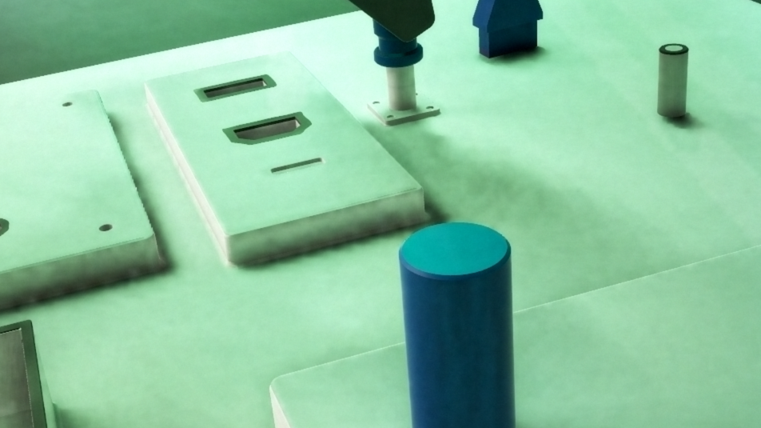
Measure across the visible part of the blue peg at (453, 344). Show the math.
Actual size: about 1.6 cm
Opposite edges: (405, 345), (513, 343)
Size in pixels = sqrt((513 - 405)^2 + (345 - 343)^2) = 108 px
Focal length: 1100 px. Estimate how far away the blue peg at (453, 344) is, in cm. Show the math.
Depth = focal length * actual size / size in pixels = 1100 * 1.6 / 108 = 16.3 cm
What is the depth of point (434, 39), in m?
0.385
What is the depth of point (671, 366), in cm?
18.4
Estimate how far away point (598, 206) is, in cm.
26.5
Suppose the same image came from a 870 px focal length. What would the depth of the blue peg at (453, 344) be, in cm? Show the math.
Depth = focal length * actual size / size in pixels = 870 * 1.6 / 108 = 12.9 cm
